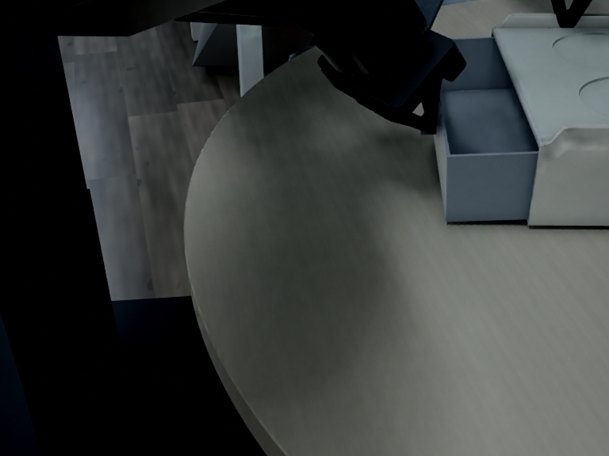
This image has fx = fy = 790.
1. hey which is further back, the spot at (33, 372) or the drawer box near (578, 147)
the spot at (33, 372)
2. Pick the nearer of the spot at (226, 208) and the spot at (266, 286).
the spot at (266, 286)
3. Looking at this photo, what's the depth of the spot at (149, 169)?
around 216.0 cm
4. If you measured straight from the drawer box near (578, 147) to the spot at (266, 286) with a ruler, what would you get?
around 24.1 cm
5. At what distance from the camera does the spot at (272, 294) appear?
around 54.0 cm
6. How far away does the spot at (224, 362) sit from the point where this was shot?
around 48.6 cm
